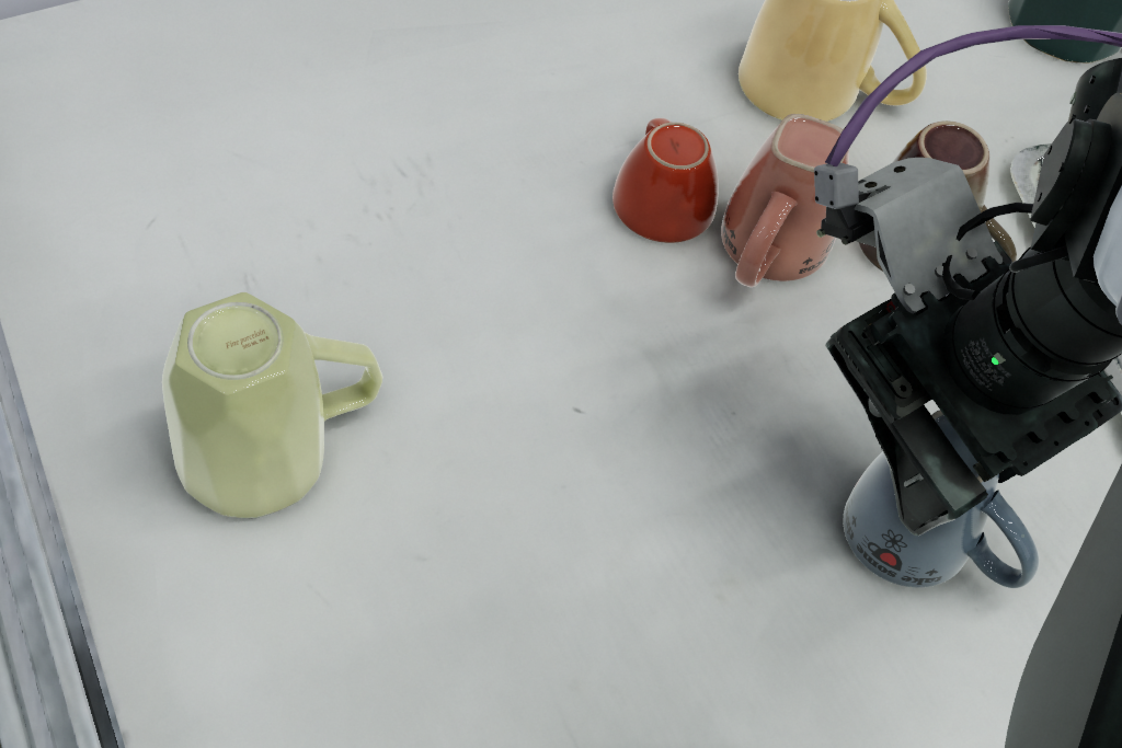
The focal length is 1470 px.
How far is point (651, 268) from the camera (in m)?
0.91
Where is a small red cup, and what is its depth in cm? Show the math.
Location: (654, 203)
Edges: (654, 240), (683, 123)
Span in pixels = sqrt((683 - 654)^2 + (240 - 123)^2) = 121 px
Physical span ≈ 7.4 cm
Distance from the camera = focal length * physical span / span in pixels = 1470 * 7.4 / 121 = 89.9 cm
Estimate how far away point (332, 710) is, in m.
0.74
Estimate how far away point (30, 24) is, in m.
1.00
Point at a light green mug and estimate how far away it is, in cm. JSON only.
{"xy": [236, 409], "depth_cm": 72.0}
